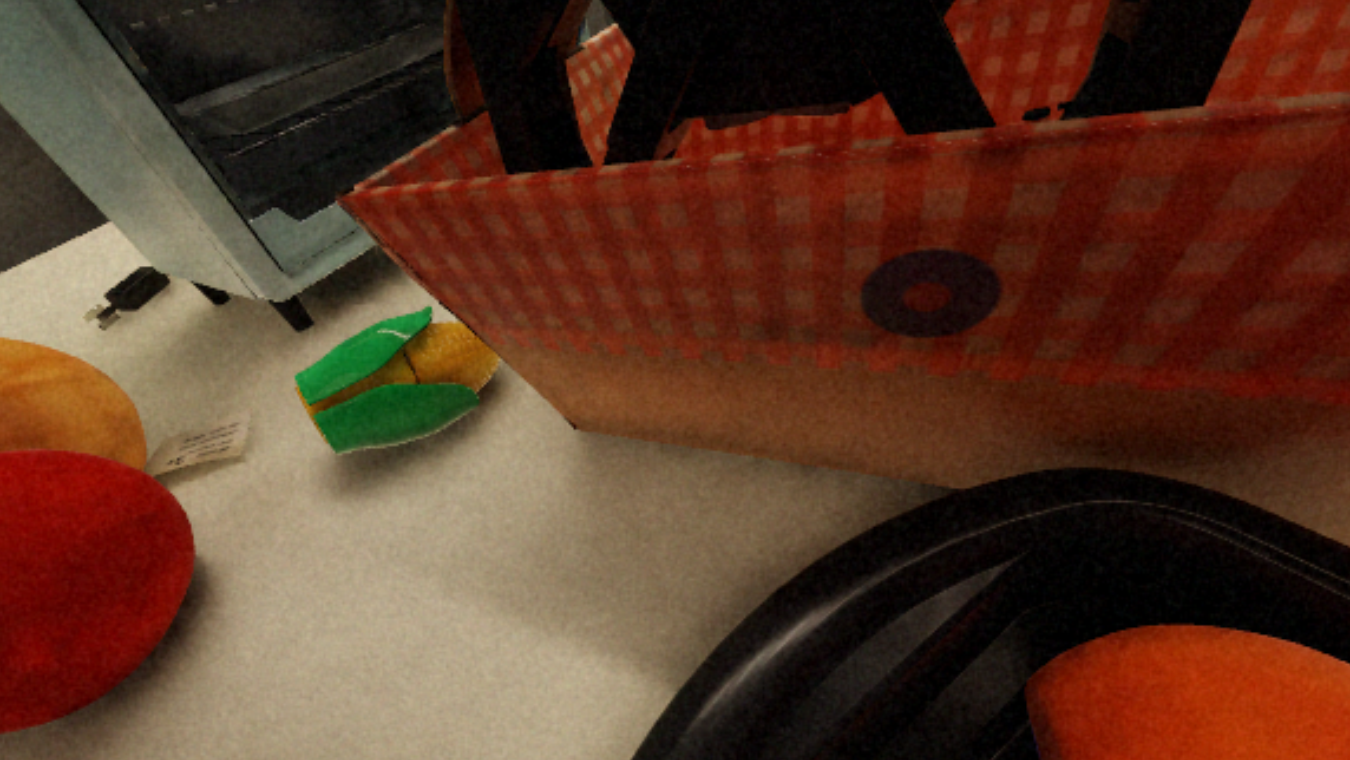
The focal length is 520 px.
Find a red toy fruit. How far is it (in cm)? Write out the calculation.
Position in the image: (46, 560)
Edge pixels: (31, 449), (31, 726)
Apparent size = 726 − 449 = 277 px
True size ≈ 7.8 cm
Distance from the camera = focal length × true size ÷ apparent size = 520 × 7.8 ÷ 277 = 14.6 cm
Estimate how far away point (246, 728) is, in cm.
14.3
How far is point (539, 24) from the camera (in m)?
0.116
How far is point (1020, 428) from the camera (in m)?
0.111
